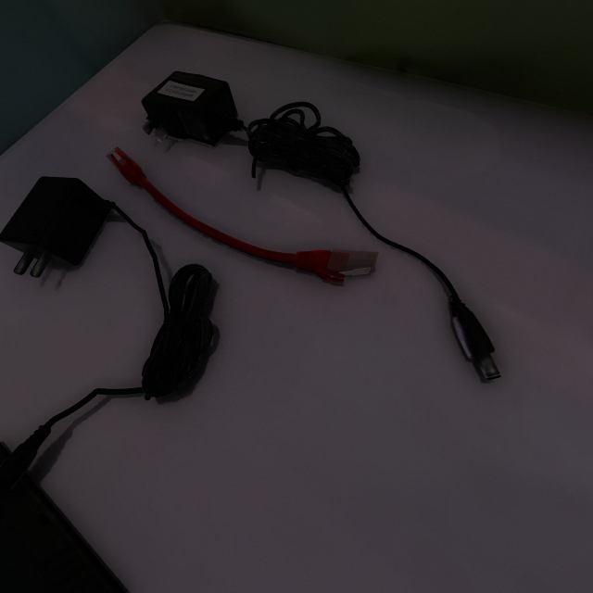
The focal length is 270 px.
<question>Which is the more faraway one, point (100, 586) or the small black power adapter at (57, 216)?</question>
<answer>The small black power adapter at (57, 216)</answer>
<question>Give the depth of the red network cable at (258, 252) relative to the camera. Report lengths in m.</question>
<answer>0.157m</answer>
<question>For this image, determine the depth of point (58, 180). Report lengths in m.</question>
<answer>0.169m</answer>
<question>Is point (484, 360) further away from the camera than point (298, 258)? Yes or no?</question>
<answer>No</answer>
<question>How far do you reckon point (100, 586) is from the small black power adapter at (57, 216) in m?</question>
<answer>0.180m</answer>
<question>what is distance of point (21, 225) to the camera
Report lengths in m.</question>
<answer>0.159m</answer>
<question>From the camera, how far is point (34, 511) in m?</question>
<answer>0.118m</answer>
